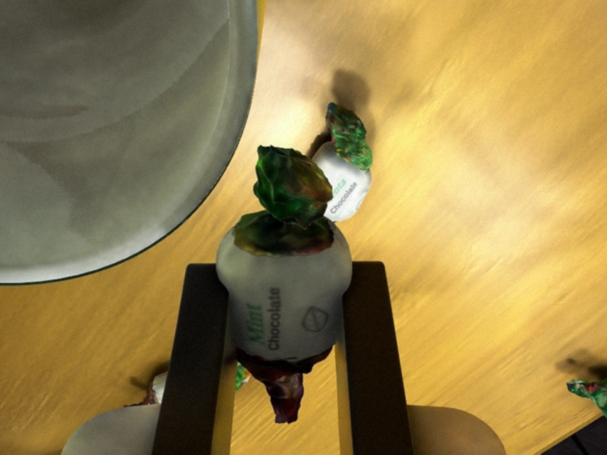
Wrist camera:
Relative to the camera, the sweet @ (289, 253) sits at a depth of 3.8 inches.
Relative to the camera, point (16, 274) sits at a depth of 5.8 inches.
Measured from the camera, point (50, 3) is 7.5 inches away.
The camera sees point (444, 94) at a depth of 8.4 inches.
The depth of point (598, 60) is 8.1 inches.
